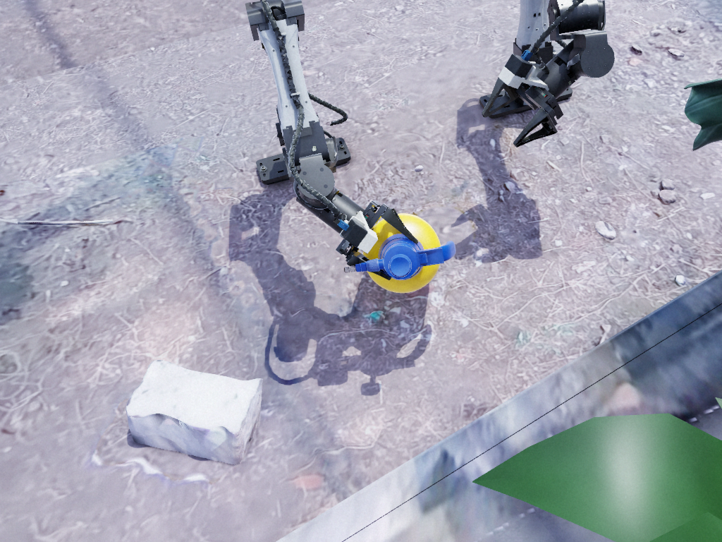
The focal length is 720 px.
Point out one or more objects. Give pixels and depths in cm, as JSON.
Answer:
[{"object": "white block", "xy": [156, 404], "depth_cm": 120.1}]

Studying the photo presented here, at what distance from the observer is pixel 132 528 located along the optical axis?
3.772ft

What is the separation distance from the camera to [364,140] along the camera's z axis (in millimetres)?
1601

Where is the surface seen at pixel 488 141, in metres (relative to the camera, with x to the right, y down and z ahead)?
(0.276, -0.280, 1.570)

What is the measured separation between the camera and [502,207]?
1.495 meters

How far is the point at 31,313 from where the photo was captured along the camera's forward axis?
1418 mm

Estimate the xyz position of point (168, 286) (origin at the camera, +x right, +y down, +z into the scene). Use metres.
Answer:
(-0.380, 0.031, 1.428)

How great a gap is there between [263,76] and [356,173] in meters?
0.463

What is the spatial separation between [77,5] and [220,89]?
2.292 ft

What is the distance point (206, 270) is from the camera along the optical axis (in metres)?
1.441

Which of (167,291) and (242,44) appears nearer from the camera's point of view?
(167,291)

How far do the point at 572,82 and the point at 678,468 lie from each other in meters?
0.971

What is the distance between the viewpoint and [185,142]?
1.664 meters

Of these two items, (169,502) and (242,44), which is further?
(242,44)

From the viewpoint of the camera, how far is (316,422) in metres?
1.232

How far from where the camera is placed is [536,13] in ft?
4.738

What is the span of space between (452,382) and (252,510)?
1.295 ft

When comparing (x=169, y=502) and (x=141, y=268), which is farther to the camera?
(x=141, y=268)
